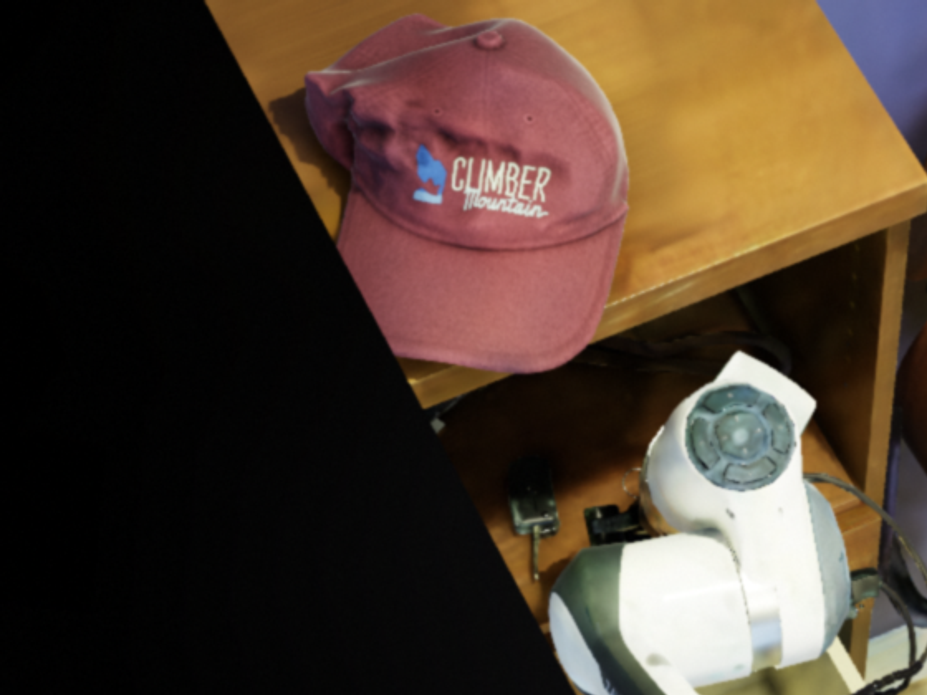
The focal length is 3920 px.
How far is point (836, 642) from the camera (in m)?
2.877
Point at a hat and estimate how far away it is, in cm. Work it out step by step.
Pixel: (480, 166)
Edge pixels: (342, 222), (627, 159)
Size in the image = √((627 − 342)² + (222 − 159)²) = 292 px
Physical size ≈ 18.0 cm
Distance from the camera = focal length × physical size ÷ size in the image = 3920 × 18.0 ÷ 292 = 241.6 cm
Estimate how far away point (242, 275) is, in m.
1.036
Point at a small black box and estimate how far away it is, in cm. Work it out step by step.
Pixel: (528, 484)
Edge pixels: (513, 521), (557, 513)
Size in the image = √((557 − 513)² + (521 − 513)²) = 45 px
Physical size ≈ 3.2 cm
Distance from the camera = focal length × physical size ÷ size in the image = 3920 × 3.2 ÷ 45 = 278.8 cm
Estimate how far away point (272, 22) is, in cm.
251.2
